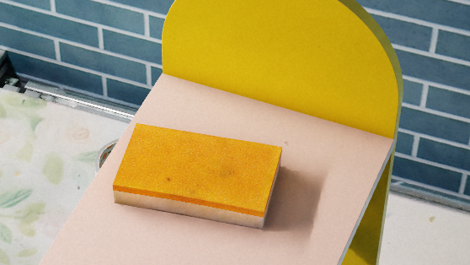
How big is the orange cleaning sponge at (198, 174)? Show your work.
True size ≈ 11.7 cm
Endpoints: (121, 161), (273, 188)
Size in the image = √((273 - 121)² + (188 - 161)²) = 154 px
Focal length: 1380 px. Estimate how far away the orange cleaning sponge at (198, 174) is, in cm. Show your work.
Distance = focal length × true size / size in the image = 1380 × 11.7 / 154 = 104.8 cm
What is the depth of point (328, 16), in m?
1.022
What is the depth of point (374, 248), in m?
1.179
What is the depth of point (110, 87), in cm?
175.4
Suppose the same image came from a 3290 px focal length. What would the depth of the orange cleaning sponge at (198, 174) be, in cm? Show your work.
Distance = focal length × true size / size in the image = 3290 × 11.7 / 154 = 250.0 cm
